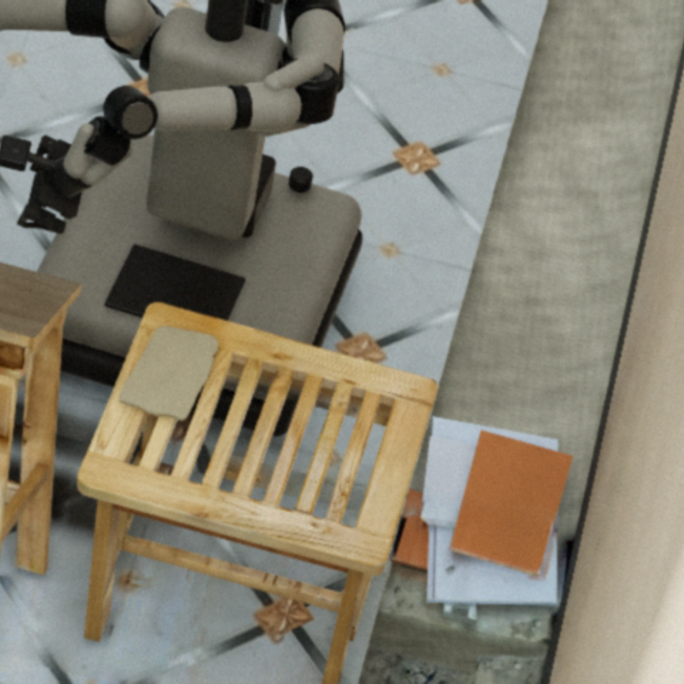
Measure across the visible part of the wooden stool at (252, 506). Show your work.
Physical size ≈ 47.1 cm
Edges: (84, 459), (391, 546)
Size in pixels = √((391 − 84)² + (546 − 459)²) = 319 px
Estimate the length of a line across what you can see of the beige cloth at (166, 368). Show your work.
Physical size ≈ 10.7 cm
Edges: (141, 356), (202, 386)
Size in pixels = √((202 − 141)² + (386 − 356)²) = 68 px
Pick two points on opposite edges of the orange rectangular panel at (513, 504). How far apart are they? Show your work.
Physical size ≈ 15.8 cm
Edges: (464, 490), (555, 516)
Size in pixels = √((555 − 464)² + (516 − 490)²) = 95 px
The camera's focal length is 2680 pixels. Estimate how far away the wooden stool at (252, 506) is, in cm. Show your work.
Distance from the camera = focal length × physical size / size in pixels = 2680 × 47.1 / 319 = 395.7 cm
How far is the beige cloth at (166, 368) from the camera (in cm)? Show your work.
Distance from the camera = focal length × physical size / size in pixels = 2680 × 10.7 / 68 = 421.7 cm
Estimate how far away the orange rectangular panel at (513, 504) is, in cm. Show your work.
Distance from the camera = focal length × physical size / size in pixels = 2680 × 15.8 / 95 = 445.7 cm
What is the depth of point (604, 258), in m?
4.97
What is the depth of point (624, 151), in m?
5.17
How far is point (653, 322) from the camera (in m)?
3.95
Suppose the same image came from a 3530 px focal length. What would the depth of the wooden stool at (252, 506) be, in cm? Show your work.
Distance from the camera = focal length × physical size / size in pixels = 3530 × 47.1 / 319 = 521.2 cm
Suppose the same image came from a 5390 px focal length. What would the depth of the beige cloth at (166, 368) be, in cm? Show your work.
Distance from the camera = focal length × physical size / size in pixels = 5390 × 10.7 / 68 = 848.1 cm
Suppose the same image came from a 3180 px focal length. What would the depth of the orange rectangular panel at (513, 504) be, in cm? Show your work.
Distance from the camera = focal length × physical size / size in pixels = 3180 × 15.8 / 95 = 528.9 cm
